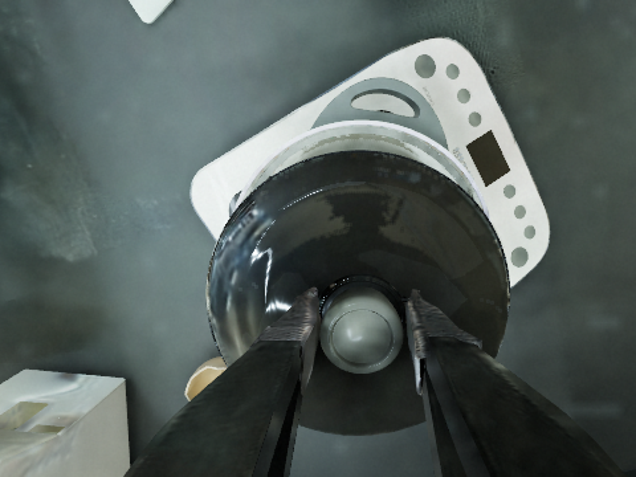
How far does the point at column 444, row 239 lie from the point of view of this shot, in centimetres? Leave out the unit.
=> 12
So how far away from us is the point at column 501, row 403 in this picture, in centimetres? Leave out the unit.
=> 7
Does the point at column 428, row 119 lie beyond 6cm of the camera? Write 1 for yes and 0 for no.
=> 1
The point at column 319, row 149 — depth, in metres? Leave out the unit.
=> 0.20
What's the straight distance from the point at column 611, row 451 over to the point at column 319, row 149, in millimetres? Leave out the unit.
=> 330
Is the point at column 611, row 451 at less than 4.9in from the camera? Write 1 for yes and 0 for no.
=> 0
